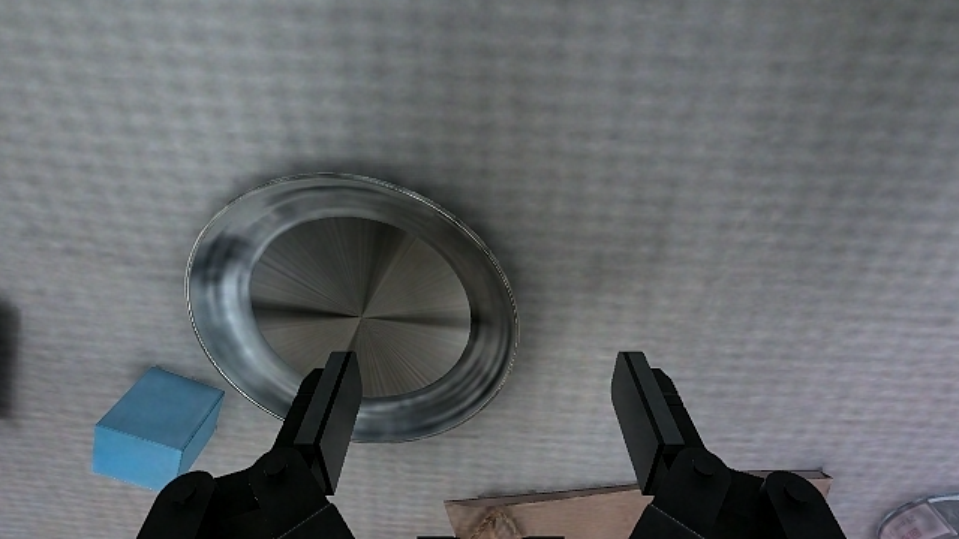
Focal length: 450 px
Left/right offset of the plate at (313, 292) with respect to the end effector?
A: 2.9 inches right
B: 2.9 inches left
Answer: B
Left/right offset of the blue cube with respect to the end effector?
A: 5.9 inches right
B: 5.9 inches left
Answer: B
Left/right offset of pixel (555, 166) with respect to the end effector?
A: 1.0 inches right
B: 1.0 inches left
Answer: A
Left/right offset of pixel (465, 342) with respect to the end effector (inches)?
Answer: 0.3 inches left
Left/right offset of pixel (408, 54) with respect to the end effector?
A: 1.0 inches left
B: 1.0 inches right
Answer: A
The plate — how far ahead of the fingertips along the approach axis?
A: 1.7 inches
B: 1.1 inches
Answer: A
